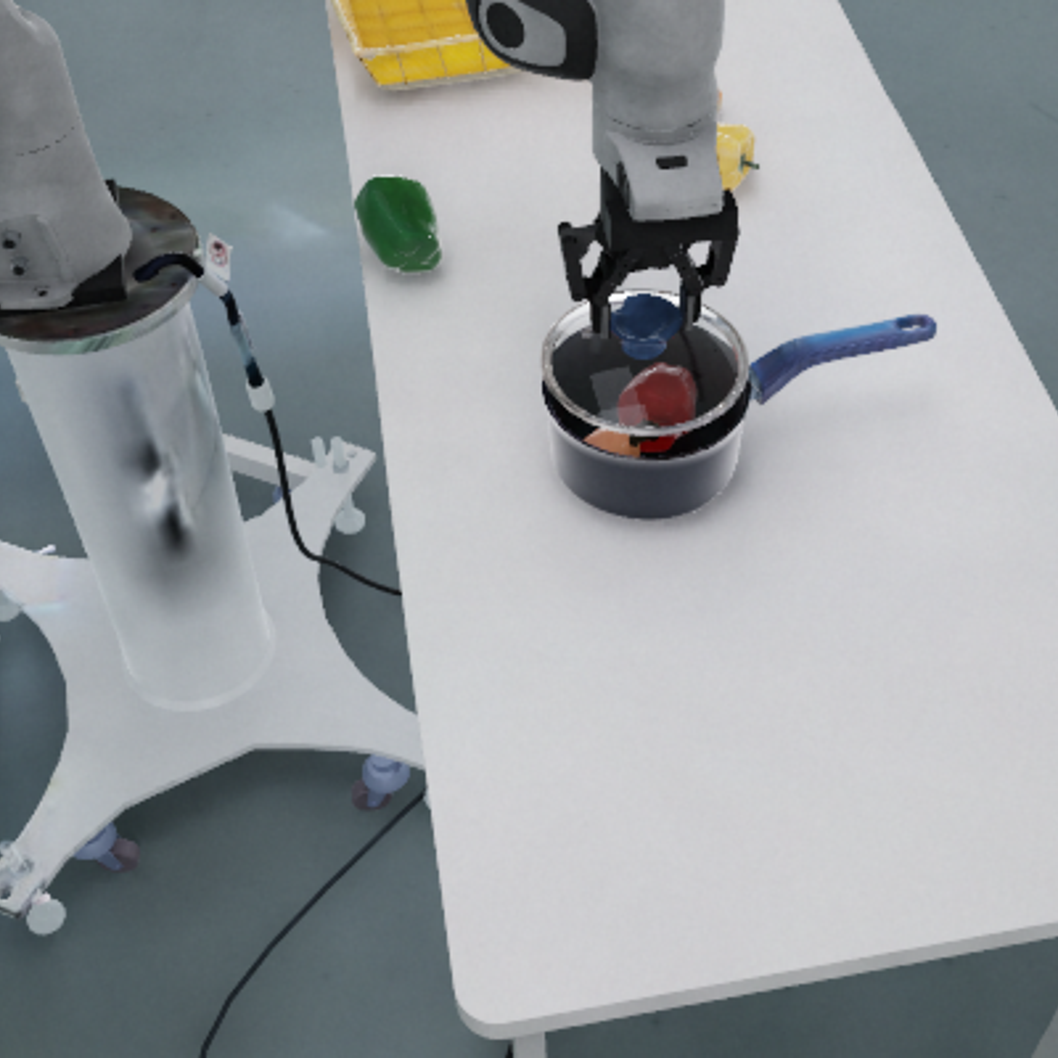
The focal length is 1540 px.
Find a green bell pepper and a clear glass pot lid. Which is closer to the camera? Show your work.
Green bell pepper: pixel (398, 234), depth ≈ 143.9 cm
Clear glass pot lid: pixel (641, 363), depth ≈ 124.0 cm
Compare the depths: 124.0 < 143.9
Answer: clear glass pot lid
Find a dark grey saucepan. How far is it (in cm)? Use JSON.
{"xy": [704, 458], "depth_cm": 124.4}
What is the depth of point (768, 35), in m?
1.791
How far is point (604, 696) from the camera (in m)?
1.172
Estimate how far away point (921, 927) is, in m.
1.057
